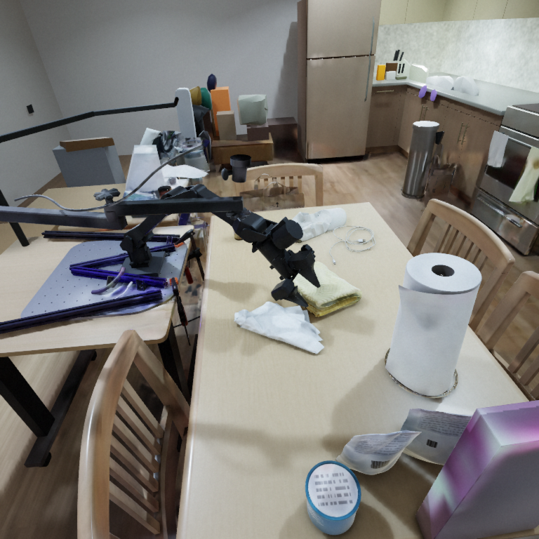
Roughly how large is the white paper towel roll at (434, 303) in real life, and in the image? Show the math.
Actual span ~ 32.3 cm
Opposite edges: (414, 394), (446, 254)
Apparent span = sqrt((446 - 414)**2 + (394 - 254)**2) = 144 px
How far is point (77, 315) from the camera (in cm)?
102.8
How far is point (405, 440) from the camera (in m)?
0.553
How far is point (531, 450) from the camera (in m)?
0.384
